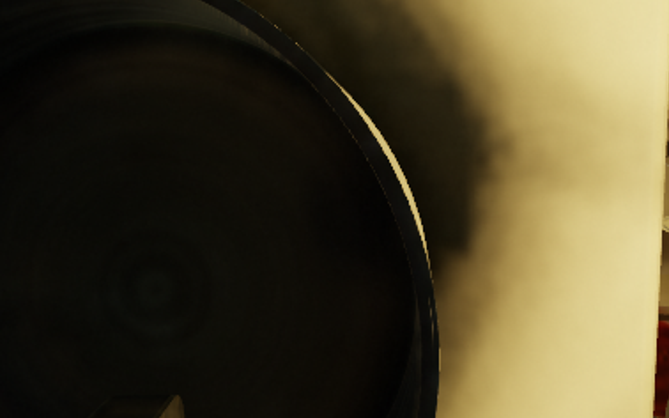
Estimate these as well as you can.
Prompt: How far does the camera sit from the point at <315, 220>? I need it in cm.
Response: approximately 17.6 cm

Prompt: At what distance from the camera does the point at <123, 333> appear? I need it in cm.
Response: approximately 18.4 cm

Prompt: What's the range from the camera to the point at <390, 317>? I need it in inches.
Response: approximately 6.9 in

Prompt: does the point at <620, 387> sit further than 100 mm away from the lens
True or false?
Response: true

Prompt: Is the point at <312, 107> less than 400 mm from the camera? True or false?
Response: true

